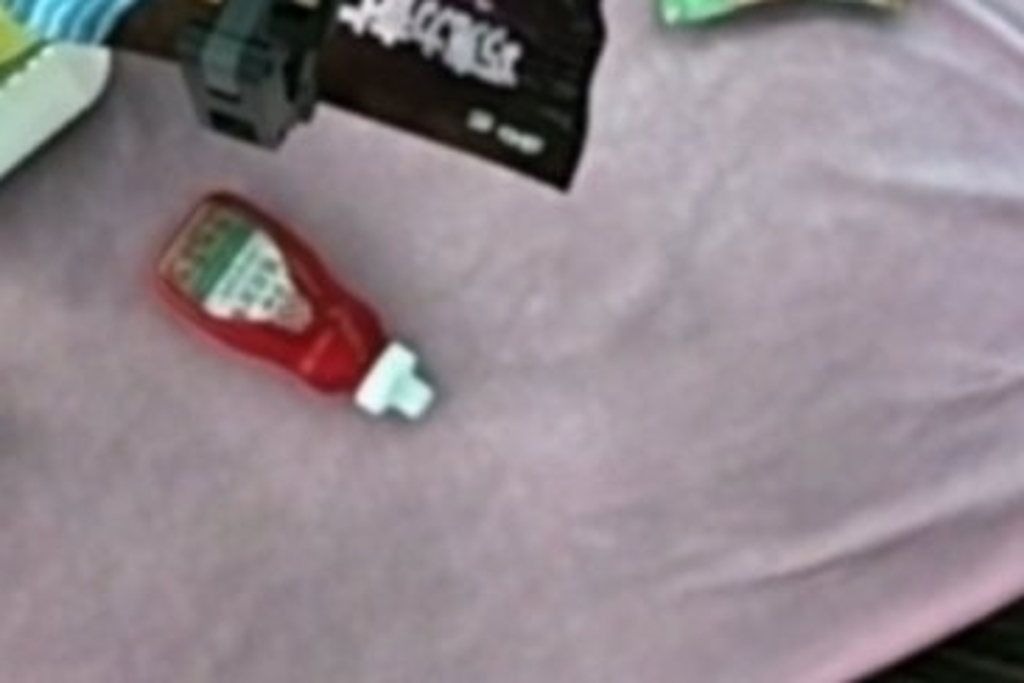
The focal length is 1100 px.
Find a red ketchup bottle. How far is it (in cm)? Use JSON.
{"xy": [317, 331], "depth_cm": 60.7}
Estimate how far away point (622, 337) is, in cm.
67.0
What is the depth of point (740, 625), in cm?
63.7
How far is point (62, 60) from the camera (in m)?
0.573
